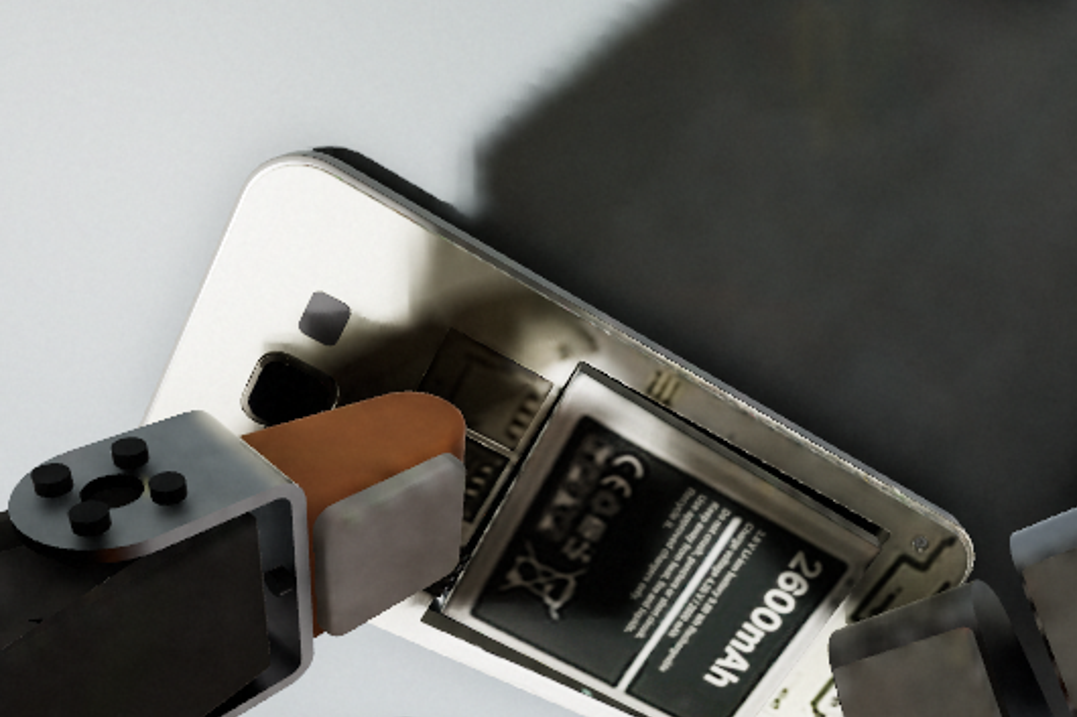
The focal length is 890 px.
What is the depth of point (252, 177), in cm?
13.4
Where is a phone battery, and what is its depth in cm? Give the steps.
Location: (628, 527)
Endpoints: (510, 486), (803, 653)
Size in pixels = sqrt((803 - 510)^2 + (653 - 486)^2) = 337 px
Real size: about 6.4 cm
Depth = focal length * real size / size in pixels = 890 * 6.4 / 337 = 16.9 cm
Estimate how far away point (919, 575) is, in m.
0.170
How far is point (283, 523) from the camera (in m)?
0.114
